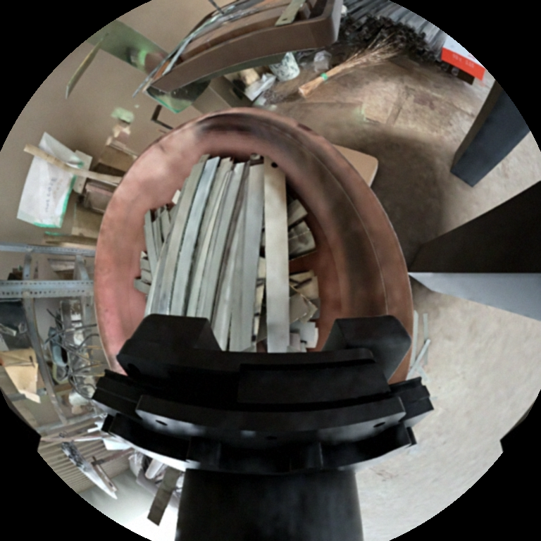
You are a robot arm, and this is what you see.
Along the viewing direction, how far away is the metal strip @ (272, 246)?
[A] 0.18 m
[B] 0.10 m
A
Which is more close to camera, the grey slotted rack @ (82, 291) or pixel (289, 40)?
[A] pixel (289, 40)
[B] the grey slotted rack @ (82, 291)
A
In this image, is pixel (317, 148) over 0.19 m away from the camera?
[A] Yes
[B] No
B
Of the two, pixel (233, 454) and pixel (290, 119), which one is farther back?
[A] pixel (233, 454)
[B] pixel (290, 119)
B
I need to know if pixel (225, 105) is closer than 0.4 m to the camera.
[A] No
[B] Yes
A
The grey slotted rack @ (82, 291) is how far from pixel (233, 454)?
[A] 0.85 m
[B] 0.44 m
A
